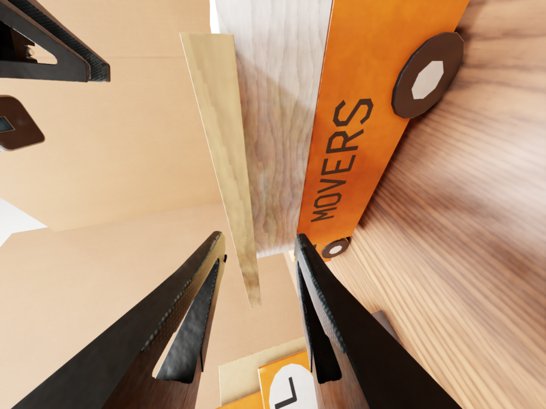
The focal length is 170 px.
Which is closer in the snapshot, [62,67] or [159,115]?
[62,67]

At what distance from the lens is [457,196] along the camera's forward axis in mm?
100

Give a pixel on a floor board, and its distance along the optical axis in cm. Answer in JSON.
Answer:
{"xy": [210, 61], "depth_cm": 2.9}

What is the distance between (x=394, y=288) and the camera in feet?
0.513

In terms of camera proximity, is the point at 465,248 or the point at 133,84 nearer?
the point at 465,248

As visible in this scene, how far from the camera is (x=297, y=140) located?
9.4 cm

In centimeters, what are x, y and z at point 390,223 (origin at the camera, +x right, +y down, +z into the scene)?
(10.2, 1.7, 14.9)

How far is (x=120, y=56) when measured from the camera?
0.373 m

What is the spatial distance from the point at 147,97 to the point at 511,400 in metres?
0.678

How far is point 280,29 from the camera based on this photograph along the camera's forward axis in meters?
0.063

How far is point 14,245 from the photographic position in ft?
1.975

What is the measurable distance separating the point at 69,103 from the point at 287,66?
616 mm

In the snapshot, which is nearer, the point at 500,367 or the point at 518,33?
the point at 518,33

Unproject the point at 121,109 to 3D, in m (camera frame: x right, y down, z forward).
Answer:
(-0.386, -0.244, 0.438)

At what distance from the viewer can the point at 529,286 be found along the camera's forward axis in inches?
3.14

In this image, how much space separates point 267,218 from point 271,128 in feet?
0.211

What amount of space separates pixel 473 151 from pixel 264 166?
0.111 m

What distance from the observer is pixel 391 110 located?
0.097 m
